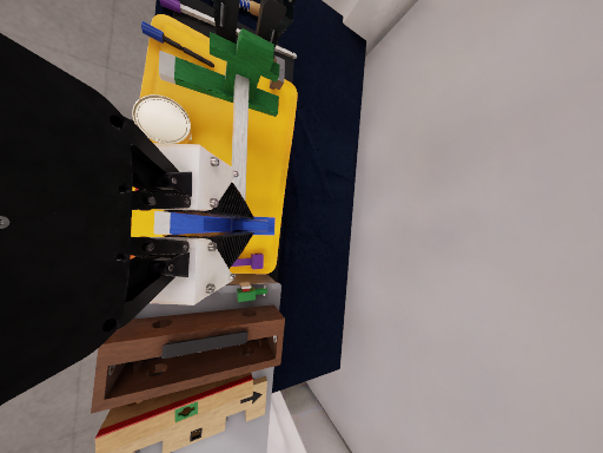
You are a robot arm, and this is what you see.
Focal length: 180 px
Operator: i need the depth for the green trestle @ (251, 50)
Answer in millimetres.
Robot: About 221 millimetres.
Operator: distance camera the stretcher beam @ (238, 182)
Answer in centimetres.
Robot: The camera is 26.1 centimetres from the stretcher beam @ (238, 182).
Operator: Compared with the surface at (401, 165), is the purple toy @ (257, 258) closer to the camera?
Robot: Yes
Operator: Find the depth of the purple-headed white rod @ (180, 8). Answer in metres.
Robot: The camera is 0.409 metres from the purple-headed white rod @ (180, 8).
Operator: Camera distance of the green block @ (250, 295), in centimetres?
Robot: Looks like 35.9 centimetres.
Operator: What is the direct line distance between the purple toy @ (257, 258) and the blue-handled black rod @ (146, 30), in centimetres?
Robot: Roughly 41.8 centimetres.
